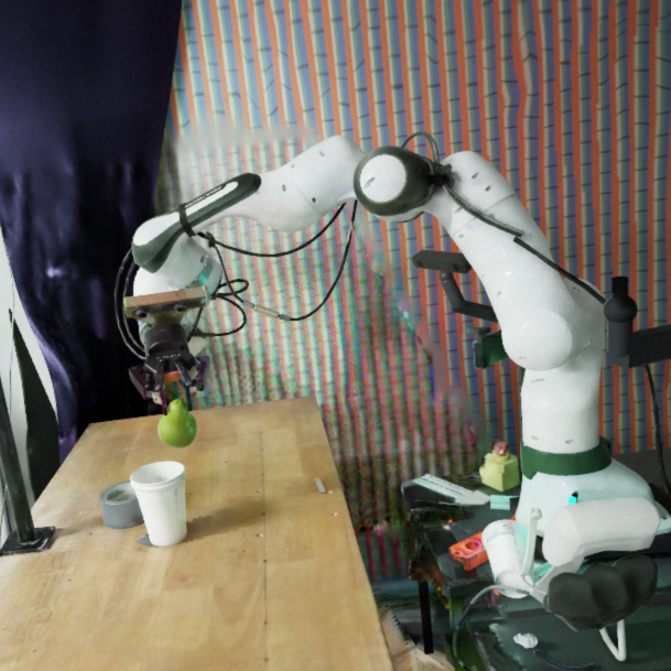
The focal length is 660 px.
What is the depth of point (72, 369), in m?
1.82
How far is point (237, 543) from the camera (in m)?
1.06
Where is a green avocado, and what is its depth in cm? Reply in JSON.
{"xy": [173, 432], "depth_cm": 106.5}
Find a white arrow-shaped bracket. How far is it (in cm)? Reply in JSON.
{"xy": [468, 499], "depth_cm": 127.3}
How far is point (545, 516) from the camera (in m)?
1.03
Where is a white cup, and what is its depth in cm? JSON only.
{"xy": [162, 512], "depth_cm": 105.8}
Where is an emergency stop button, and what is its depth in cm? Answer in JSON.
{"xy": [497, 475], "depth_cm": 128.3}
